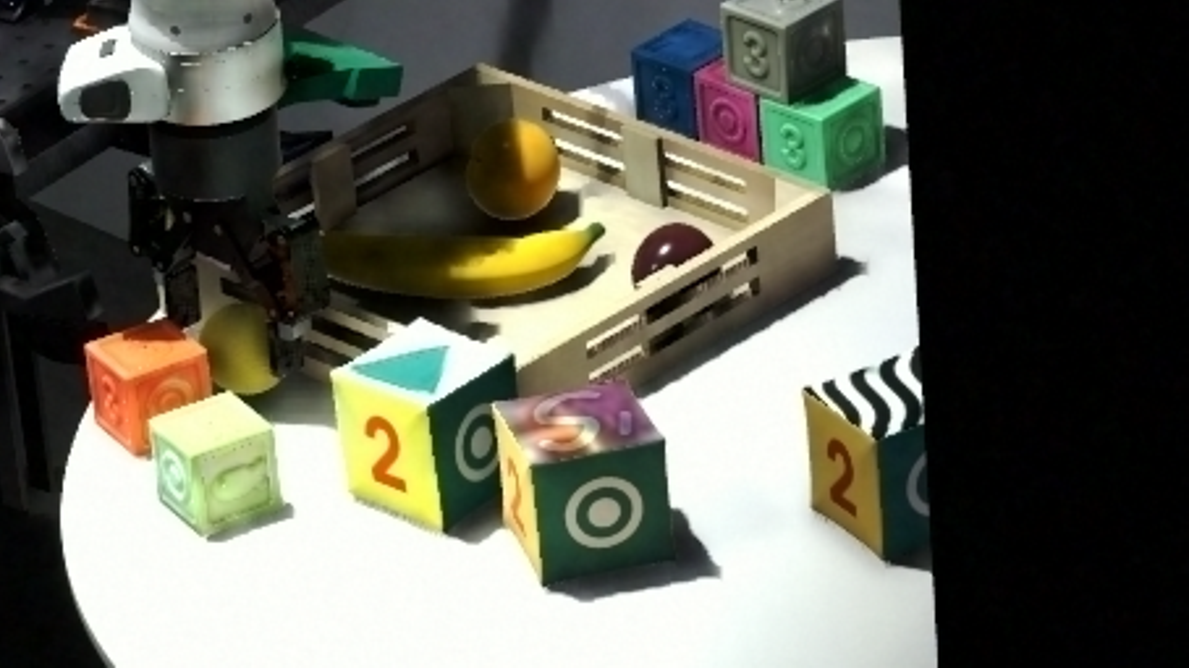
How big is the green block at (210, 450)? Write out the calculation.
Actual span ≈ 7.4 cm
Endpoints: (194, 403), (236, 523)
Span in pixels = √((236 − 194)² + (523 − 403)²) = 127 px
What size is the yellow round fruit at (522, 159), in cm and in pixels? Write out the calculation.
Actual span ≈ 5.9 cm
Endpoints: (478, 204), (547, 135)
Span in pixels = √((547 − 478)² + (204 − 135)²) = 98 px
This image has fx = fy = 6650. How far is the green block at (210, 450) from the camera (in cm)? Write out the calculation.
Depth = focal length × actual span / span in pixels = 6650 × 7.4 / 127 = 387.5 cm
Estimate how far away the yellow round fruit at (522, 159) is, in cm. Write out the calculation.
Depth = focal length × actual span / span in pixels = 6650 × 5.9 / 98 = 400.4 cm
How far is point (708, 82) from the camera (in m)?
4.090
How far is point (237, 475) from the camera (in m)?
3.752
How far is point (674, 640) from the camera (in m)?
3.607
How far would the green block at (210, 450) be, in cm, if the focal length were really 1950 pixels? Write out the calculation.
Depth = focal length × actual span / span in pixels = 1950 × 7.4 / 127 = 113.6 cm
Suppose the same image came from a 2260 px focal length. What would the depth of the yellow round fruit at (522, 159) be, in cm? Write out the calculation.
Depth = focal length × actual span / span in pixels = 2260 × 5.9 / 98 = 136.1 cm
